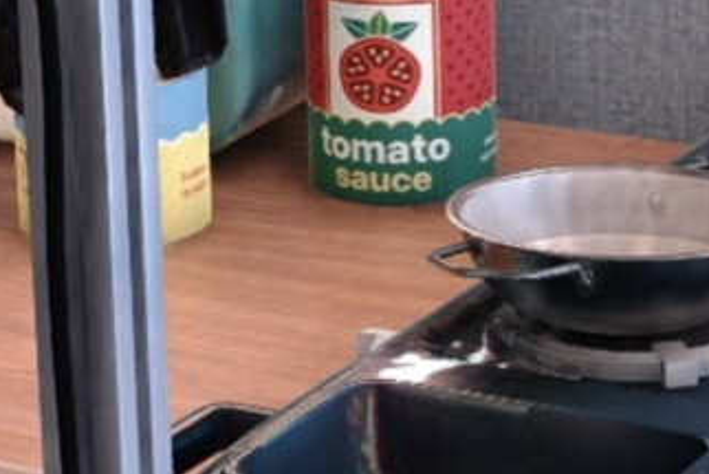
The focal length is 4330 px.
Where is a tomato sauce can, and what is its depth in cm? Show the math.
Pixel: (423, 42)
Opposite edges: (306, 68), (495, 63)
Size in the image = sqrt((495 - 306)**2 + (68 - 63)**2) = 189 px
Physical size ~ 6.4 cm
Distance = focal length * physical size / size in the image = 4330 * 6.4 / 189 = 146.6 cm
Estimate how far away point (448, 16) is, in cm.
144.4
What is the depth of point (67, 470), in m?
0.882
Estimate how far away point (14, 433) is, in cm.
127.1
